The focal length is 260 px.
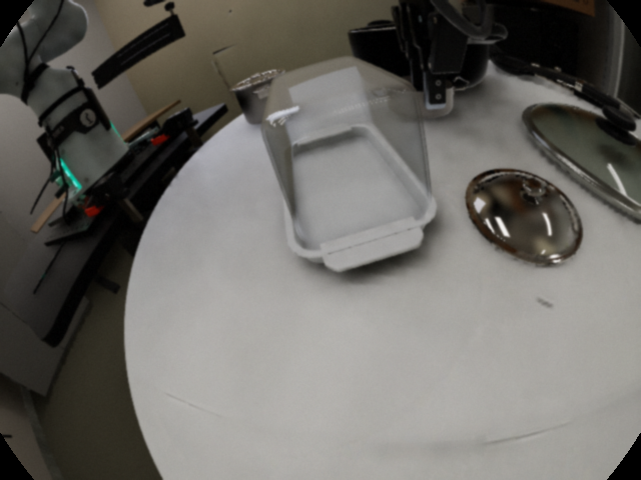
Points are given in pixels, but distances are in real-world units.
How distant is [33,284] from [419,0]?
2.235ft

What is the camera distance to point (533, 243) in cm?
11.6

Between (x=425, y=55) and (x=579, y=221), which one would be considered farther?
(x=425, y=55)

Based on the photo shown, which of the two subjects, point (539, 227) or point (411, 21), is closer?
point (539, 227)

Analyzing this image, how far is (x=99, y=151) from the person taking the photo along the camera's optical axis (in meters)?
0.33

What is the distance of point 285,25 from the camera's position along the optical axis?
1209 millimetres

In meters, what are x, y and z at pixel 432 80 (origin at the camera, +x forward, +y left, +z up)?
(0.193, -0.104, 0.149)

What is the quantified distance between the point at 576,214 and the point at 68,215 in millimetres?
662

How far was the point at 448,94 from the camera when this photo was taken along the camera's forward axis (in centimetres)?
23.5

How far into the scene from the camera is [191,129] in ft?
1.29

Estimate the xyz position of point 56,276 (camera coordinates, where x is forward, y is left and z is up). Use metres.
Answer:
(0.231, 0.385, -0.053)

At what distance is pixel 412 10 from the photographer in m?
0.15

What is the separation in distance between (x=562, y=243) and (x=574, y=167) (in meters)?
0.10

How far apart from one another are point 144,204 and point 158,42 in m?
0.64

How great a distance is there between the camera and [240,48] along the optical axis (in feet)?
4.58

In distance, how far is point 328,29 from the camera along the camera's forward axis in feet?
3.87

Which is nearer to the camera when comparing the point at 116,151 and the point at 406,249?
the point at 406,249

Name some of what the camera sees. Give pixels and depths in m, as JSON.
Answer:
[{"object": "kitchen utensil", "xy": [571, 91], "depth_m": 0.254}, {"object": "steel pot lid", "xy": [546, 229], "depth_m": 0.114}, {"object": "clear rectangular container", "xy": [317, 139], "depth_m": 0.108}]
